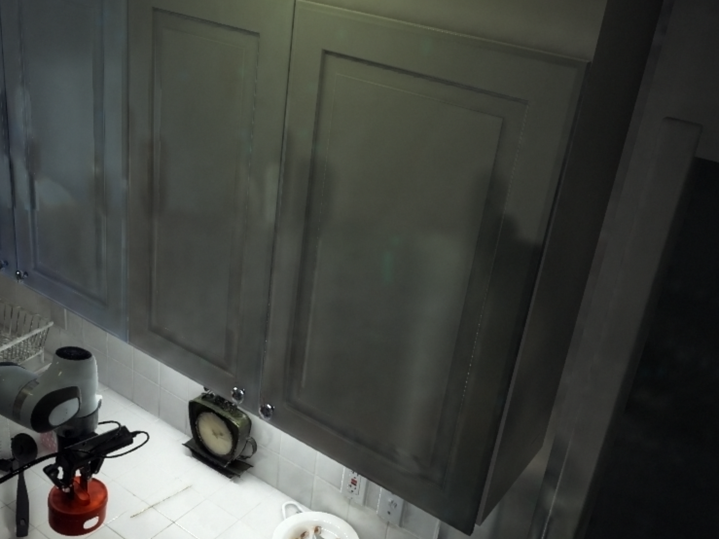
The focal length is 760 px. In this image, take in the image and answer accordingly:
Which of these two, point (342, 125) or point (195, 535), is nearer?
point (342, 125)

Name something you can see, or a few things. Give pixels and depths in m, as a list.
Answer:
- green scale clock [220, 429]: 1.966 m
- cabinet door [406, 197]: 1.128 m
- black kitchen utensil [20, 530]: 1.722 m
- red container [64, 509]: 1.584 m
- white dish rack [34, 361]: 2.359 m

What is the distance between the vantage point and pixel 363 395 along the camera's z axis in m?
1.291

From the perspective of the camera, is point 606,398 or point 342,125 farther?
point 606,398

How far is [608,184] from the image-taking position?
48.60 inches

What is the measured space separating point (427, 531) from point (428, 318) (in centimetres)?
75.7

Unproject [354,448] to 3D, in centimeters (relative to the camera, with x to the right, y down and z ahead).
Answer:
(-0.9, 31.6, 133.8)

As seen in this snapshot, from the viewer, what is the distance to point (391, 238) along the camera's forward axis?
116.4 centimetres

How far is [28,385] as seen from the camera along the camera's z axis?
4.633 ft

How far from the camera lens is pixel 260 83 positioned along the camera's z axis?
1223 millimetres

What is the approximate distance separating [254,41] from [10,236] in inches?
35.94

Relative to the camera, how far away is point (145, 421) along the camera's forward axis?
2.166m

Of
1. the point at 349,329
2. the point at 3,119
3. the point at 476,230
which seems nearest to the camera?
the point at 476,230

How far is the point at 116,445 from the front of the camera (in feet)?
4.999

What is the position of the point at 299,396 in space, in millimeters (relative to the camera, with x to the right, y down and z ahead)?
(-110, 232, 1383)

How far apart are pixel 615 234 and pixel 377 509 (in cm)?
89.0

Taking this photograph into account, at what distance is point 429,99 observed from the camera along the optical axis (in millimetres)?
1060

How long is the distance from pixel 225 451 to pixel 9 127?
3.119 ft
